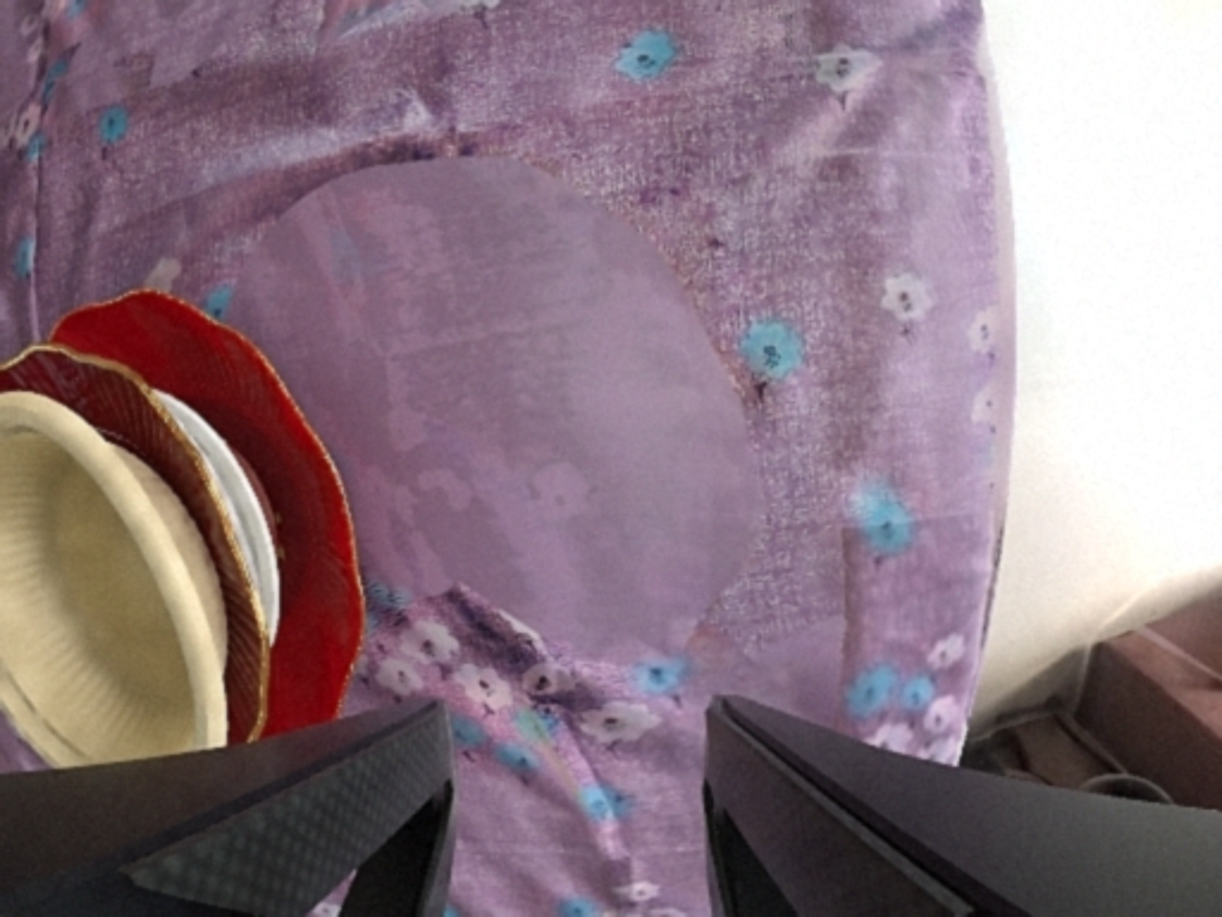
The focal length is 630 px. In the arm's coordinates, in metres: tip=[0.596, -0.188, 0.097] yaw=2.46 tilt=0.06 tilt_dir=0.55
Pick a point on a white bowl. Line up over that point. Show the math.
White bowl: pixel (258, 517)
Spot straight below the gripper: (611, 469)
Error right in the image ≈ -0.128 m
Error up in the image ≈ -0.009 m
Image right, in the arm's axes = (cos(yaw), sin(yaw)) = (cos(2.46), sin(2.46)) = (-0.777, 0.630)
Image up, in the arm's axes = (-sin(yaw), cos(yaw)) = (-0.630, -0.777)
Move = error right × image right + error up × image up = -0.128 × (-0.777, 0.630) + (-0.009) × (-0.630, -0.777) = (0.105, -0.074) m
Target = tip + move = (0.596, -0.188) + (0.105, -0.074) = (0.701, -0.262) m
Length of the move = √(0.105² + (-0.074)²) = 0.128 m
Lined up to begin with (within 0.02 m)? 0.128 ≥ 0.02, so no
